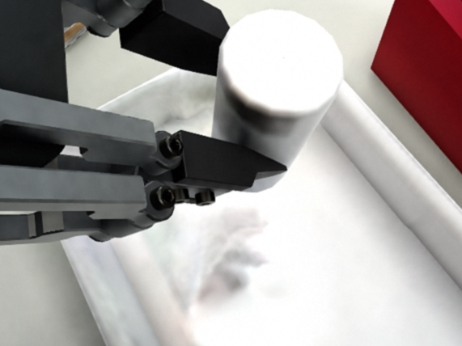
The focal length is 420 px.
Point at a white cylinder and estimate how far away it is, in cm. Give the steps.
Pixel: (277, 93)
Opposite edges: (218, 59), (328, 107)
Apparent size = sqrt((328 - 218)^2 + (107 - 59)^2) = 120 px
Actual size: about 3.3 cm
Depth = focal length * actual size / apparent size = 420 * 3.3 / 120 = 11.6 cm
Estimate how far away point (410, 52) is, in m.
0.255
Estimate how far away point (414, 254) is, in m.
0.252
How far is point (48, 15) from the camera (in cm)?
8.3
